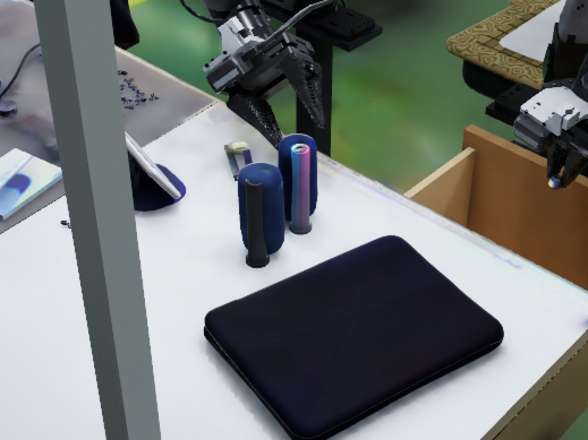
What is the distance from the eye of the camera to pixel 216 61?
3.728ft

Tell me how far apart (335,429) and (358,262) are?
20.0 cm

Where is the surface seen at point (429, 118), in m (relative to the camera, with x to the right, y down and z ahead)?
(0.334, -0.250, 2.677)

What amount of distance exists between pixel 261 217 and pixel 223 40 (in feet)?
0.629

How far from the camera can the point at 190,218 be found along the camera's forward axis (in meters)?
1.182

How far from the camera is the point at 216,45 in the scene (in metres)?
2.950

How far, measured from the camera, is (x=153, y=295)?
1089 mm

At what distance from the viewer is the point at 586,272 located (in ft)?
4.377

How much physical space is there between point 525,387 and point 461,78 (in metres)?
1.919

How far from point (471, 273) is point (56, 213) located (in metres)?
0.446

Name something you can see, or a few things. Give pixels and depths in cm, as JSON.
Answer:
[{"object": "white smartphone", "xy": [139, 153], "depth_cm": 116.5}, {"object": "black rounded rectangular slab", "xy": [377, 307], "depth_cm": 103.3}]

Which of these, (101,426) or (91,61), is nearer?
(91,61)

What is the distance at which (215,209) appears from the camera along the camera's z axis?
3.919ft

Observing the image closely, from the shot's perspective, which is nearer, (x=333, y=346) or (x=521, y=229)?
(x=333, y=346)

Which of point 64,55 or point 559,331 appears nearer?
point 64,55

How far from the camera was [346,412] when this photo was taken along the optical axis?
3.081 feet

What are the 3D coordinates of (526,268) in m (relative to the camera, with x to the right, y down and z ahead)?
(0.238, 0.050, 1.116)

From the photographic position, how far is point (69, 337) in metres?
1.045
